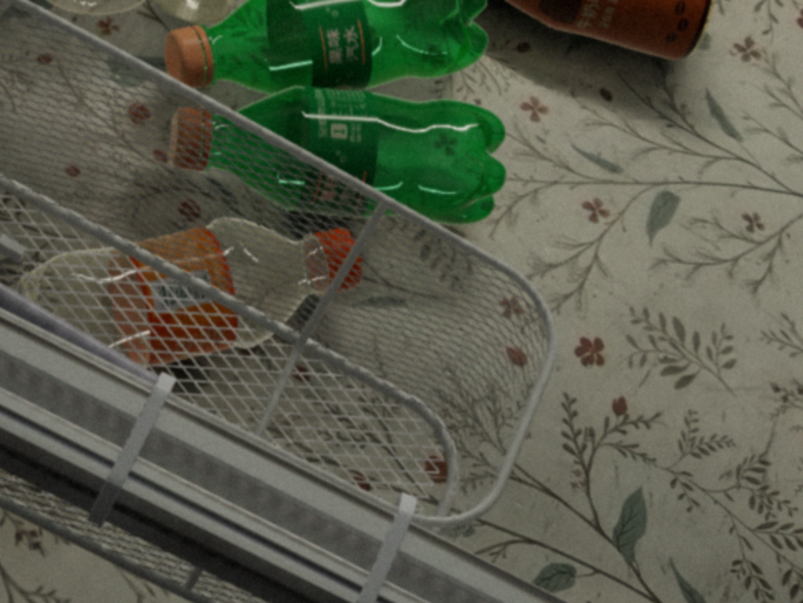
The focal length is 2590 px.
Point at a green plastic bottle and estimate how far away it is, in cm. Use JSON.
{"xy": [372, 13], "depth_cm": 126.6}
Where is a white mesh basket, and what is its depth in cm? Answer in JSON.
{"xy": [159, 578], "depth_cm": 81.1}
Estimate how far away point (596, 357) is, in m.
1.298
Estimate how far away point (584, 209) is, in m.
1.331
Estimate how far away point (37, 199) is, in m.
0.850
